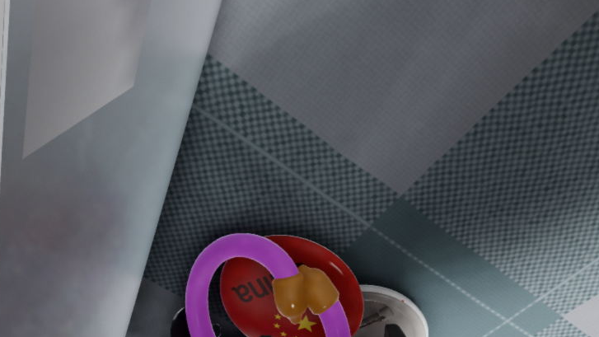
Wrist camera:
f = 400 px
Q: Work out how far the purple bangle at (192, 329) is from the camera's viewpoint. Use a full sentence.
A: From the lens, the purple bangle at (192, 329) is about 123 millimeters away.
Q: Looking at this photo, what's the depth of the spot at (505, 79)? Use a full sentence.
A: The camera's distance to the spot at (505, 79) comes out to 91 millimeters.
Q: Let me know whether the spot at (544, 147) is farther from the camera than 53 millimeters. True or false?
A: True
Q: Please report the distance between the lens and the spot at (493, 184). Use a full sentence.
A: As far as I can tell, the spot at (493, 184) is 105 millimeters from the camera.
